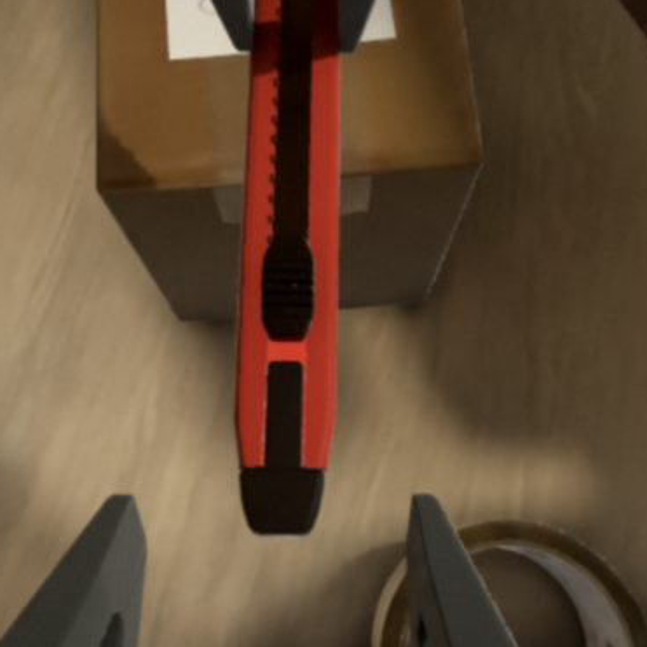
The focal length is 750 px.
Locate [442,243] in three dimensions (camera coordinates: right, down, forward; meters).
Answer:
(0.042, -0.029, 0.268)

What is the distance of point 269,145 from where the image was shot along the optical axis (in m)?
0.14

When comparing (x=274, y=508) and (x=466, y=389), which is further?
(x=466, y=389)

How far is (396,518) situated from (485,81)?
214 mm

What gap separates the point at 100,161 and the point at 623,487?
9.52 inches

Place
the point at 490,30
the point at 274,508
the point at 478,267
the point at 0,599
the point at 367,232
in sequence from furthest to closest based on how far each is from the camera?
1. the point at 490,30
2. the point at 478,267
3. the point at 0,599
4. the point at 367,232
5. the point at 274,508

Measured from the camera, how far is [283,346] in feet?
0.42

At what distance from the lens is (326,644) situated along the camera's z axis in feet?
0.97

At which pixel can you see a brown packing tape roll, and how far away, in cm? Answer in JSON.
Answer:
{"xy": [602, 609], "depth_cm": 26.8}

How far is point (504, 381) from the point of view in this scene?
0.33m

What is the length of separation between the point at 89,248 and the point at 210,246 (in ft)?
0.37

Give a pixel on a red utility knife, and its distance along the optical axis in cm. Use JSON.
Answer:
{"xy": [288, 74], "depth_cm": 14.4}

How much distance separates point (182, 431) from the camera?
1.048 ft

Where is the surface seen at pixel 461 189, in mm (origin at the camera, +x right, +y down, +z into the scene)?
(42, -41, 228)

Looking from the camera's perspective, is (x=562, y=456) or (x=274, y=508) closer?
(x=274, y=508)

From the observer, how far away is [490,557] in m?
0.30

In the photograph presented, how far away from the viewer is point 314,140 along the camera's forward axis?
136 millimetres

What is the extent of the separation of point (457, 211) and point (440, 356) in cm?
9.9

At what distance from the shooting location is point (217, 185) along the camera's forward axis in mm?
213
